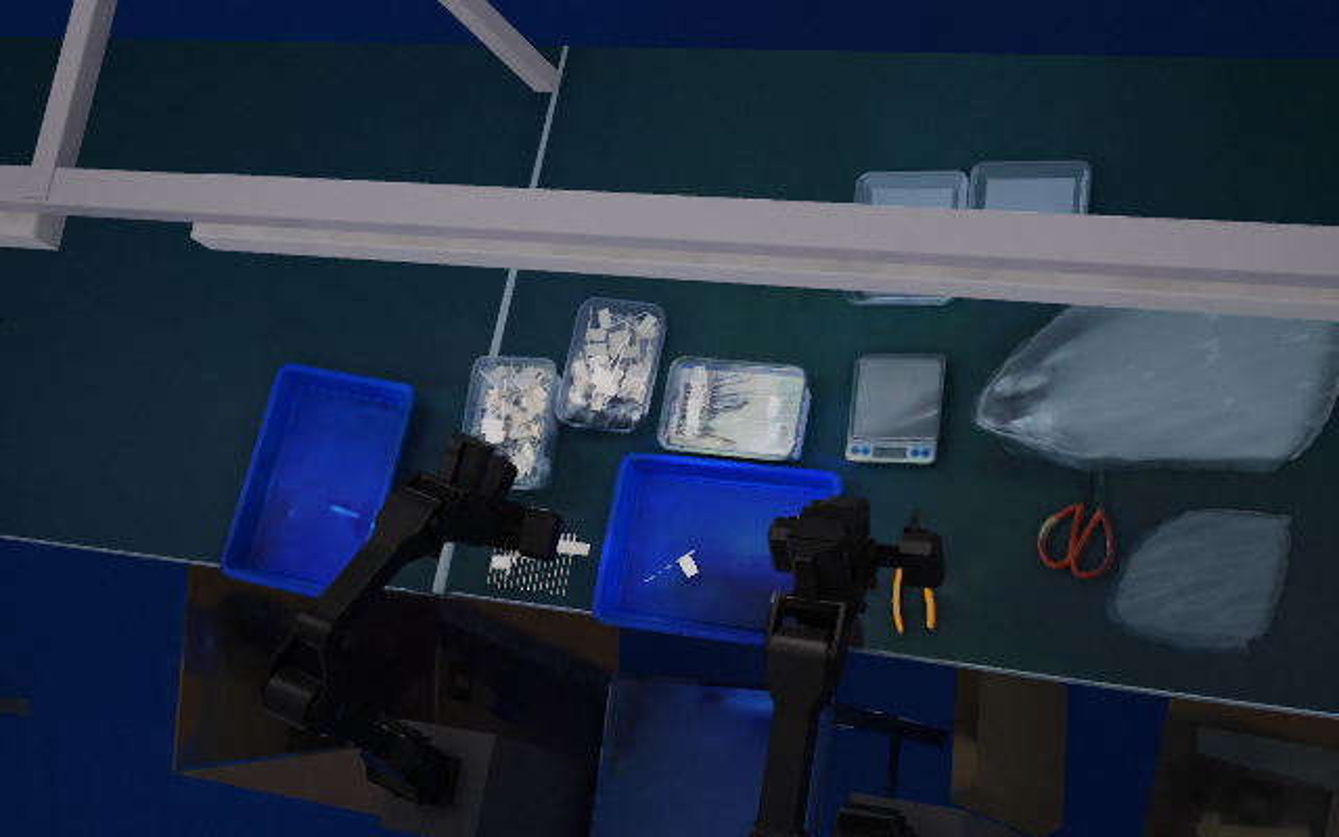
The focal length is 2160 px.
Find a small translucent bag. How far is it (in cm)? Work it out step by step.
Pixel: (1199, 601)
Edge pixels: (1117, 573), (1284, 585)
Size in the image = √((1284 − 1117)² + (585 − 573)²) = 167 px
True size ≈ 18.5 cm
Distance from the camera = focal length × true size ÷ size in the image = 2160 × 18.5 ÷ 167 = 239.3 cm
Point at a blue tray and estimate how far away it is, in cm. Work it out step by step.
Pixel: (348, 455)
Edge pixels: (285, 589), (350, 374)
Size in the image = √((350 − 285)² + (589 − 374)²) = 225 px
True size ≈ 30.4 cm
Distance from the camera = focal length × true size ÷ size in the image = 2160 × 30.4 ÷ 225 = 291.8 cm
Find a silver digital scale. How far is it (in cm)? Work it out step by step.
Pixel: (894, 417)
Edge pixels: (890, 462), (900, 354)
Size in the image = √((900 − 890)² + (462 − 354)²) = 108 px
True size ≈ 13.7 cm
Distance from the camera = focal length × true size ÷ size in the image = 2160 × 13.7 ÷ 108 = 274.0 cm
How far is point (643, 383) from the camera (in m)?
2.777
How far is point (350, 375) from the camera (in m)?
2.943
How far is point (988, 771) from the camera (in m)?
2.840
